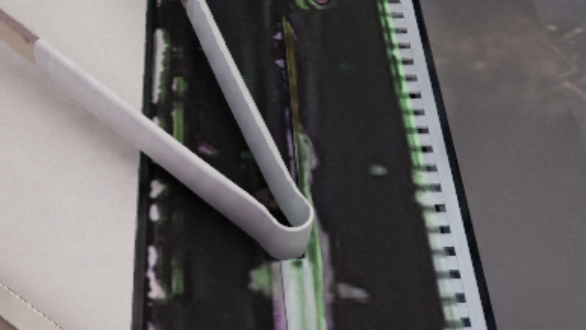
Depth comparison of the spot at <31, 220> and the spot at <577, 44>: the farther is the spot at <577, 44>.
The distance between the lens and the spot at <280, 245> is 0.385 m.
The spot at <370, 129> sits 0.441 m from the camera.
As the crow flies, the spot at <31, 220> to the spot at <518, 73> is 0.237 m.
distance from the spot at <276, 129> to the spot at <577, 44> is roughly 0.167 m
